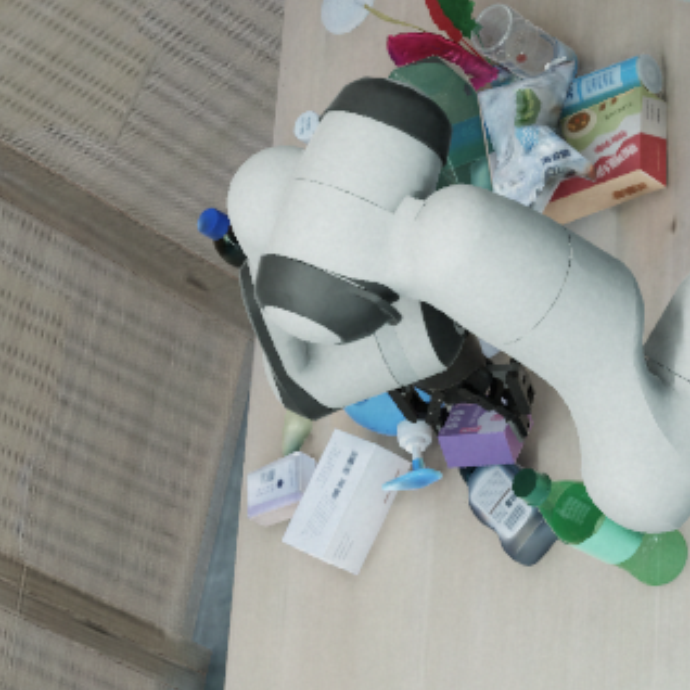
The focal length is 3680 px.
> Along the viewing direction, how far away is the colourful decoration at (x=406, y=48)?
Approximately 3.68 m.
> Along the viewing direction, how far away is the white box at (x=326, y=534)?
Approximately 3.64 m.
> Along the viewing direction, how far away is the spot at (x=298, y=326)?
Approximately 2.89 m.
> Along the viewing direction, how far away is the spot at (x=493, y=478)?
Approximately 3.54 m.
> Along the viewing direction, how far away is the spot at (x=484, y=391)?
Approximately 3.48 m.
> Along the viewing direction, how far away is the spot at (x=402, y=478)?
Approximately 3.62 m.
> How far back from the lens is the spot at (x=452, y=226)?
Approximately 2.85 m.
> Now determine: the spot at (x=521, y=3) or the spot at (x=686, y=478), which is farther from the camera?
The spot at (x=521, y=3).
